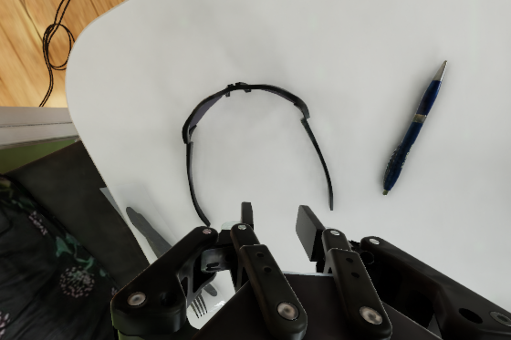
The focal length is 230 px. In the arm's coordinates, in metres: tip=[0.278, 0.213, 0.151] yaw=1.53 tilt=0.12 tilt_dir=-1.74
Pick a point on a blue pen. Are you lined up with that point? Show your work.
Blue pen: pixel (412, 134)
Where the gripper would land: (270, 174)
Error right in the picture ≈ 0.142 m
Error up in the picture ≈ 0.062 m
Picture right, in the arm's axes = (cos(yaw), sin(yaw)) = (cos(1.53), sin(1.53)) = (0.041, 0.999)
Picture up, in the arm's axes = (-sin(yaw), cos(yaw)) = (-0.999, 0.041)
Move = error right × picture right + error up × picture up = 0.142 × (0.041, 0.999) + 0.062 × (-0.999, 0.041) = (-0.056, 0.144) m
New position = tip + move = (0.278, 0.213) + (-0.056, 0.144) = (0.222, 0.357) m
Length of the move = √((-0.056)² + 0.144²) = 0.155 m
Lined up (within 0.02 m)? 0.155 ≥ 0.02, so no
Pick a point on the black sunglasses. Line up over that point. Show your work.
Black sunglasses: pixel (194, 119)
Where the gripper would land: (270, 174)
Error right in the picture ≈ -0.092 m
Error up in the picture ≈ 0.058 m
Picture right, in the arm's axes = (cos(yaw), sin(yaw)) = (cos(1.53), sin(1.53)) = (0.041, 0.999)
Picture up, in the arm's axes = (-sin(yaw), cos(yaw)) = (-0.999, 0.041)
Move = error right × picture right + error up × picture up = -0.092 × (0.041, 0.999) + 0.058 × (-0.999, 0.041) = (-0.062, -0.090) m
New position = tip + move = (0.278, 0.213) + (-0.062, -0.090) = (0.216, 0.123) m
Length of the move = √((-0.062)² + (-0.090)²) = 0.109 m
Lined up already (within 0.02 m)? 0.109 ≥ 0.02, so no
